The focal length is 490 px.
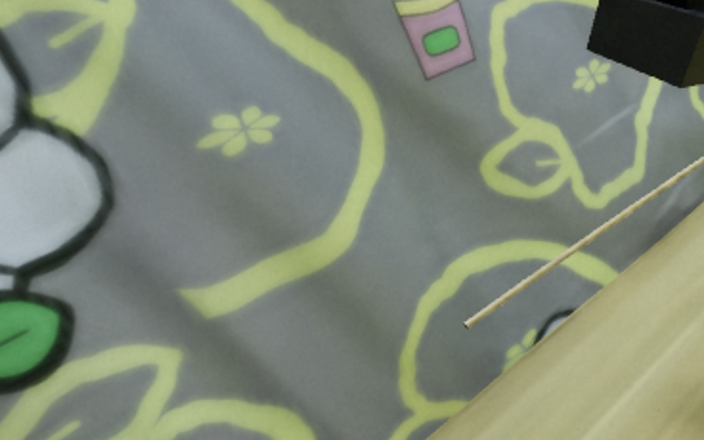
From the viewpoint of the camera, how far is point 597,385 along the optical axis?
274 millimetres

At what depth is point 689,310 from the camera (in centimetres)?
28.5

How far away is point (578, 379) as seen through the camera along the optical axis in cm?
28.8

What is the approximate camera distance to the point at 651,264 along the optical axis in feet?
1.164

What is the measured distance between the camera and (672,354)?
10.27 inches

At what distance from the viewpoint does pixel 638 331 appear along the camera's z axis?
0.295m

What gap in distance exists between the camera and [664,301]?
0.307 m

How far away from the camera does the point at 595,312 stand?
339 millimetres

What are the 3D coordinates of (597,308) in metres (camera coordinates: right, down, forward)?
(0.189, 0.068, 0.342)

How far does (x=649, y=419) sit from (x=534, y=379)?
8.6 cm

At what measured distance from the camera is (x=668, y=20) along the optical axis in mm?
137

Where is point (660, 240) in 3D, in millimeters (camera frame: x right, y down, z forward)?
(271, 18, 380)

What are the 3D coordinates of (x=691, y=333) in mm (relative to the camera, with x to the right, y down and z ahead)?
(210, 71, 266)
